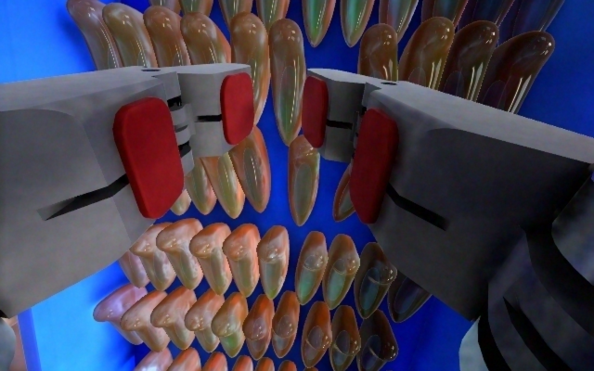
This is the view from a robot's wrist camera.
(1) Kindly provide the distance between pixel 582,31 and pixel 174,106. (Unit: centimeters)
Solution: 24.6
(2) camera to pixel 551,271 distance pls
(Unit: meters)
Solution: 0.031
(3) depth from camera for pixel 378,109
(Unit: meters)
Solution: 0.063
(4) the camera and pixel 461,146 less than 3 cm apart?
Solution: Nope.
